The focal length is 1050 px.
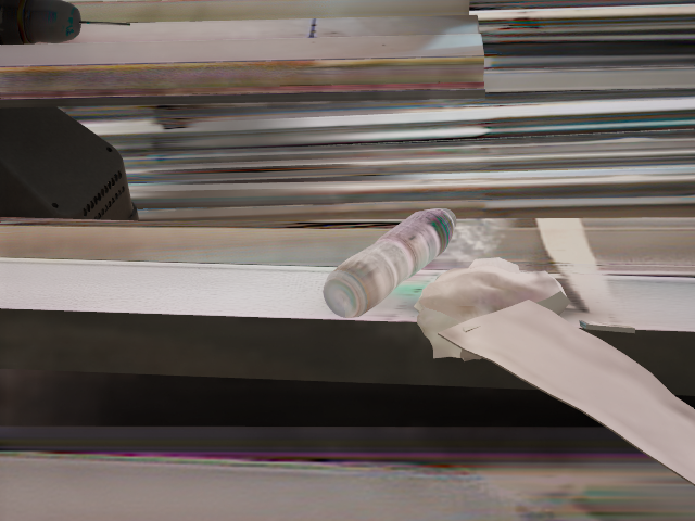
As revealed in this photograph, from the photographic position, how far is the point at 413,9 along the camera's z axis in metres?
1.021

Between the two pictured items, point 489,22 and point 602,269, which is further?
point 489,22

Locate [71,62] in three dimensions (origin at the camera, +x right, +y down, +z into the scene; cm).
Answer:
(-23.4, -16.8, 89.1)

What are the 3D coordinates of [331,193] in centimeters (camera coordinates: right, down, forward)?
(-3.2, -13.6, 214.8)

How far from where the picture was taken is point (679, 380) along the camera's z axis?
0.773 meters

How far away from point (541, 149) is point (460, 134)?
0.563 feet

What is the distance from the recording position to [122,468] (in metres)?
0.781

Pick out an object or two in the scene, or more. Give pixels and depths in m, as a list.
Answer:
- translucent bottle (416, 238): 0.806 m
- shiny metal profile (329, 134): 2.245 m
- crumpled white cloth (546, 352): 0.709 m

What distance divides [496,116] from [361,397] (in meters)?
1.482

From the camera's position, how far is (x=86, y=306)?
0.800 meters

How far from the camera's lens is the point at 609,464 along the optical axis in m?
0.762

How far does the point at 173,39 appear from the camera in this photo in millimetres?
961

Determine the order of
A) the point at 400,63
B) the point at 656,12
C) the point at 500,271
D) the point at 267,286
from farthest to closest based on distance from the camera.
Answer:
1. the point at 656,12
2. the point at 400,63
3. the point at 267,286
4. the point at 500,271

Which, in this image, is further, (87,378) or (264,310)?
(87,378)

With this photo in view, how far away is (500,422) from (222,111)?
5.216ft

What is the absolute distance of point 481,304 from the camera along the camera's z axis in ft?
2.428

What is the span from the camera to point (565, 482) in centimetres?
75.1

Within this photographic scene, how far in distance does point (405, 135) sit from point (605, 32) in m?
0.489
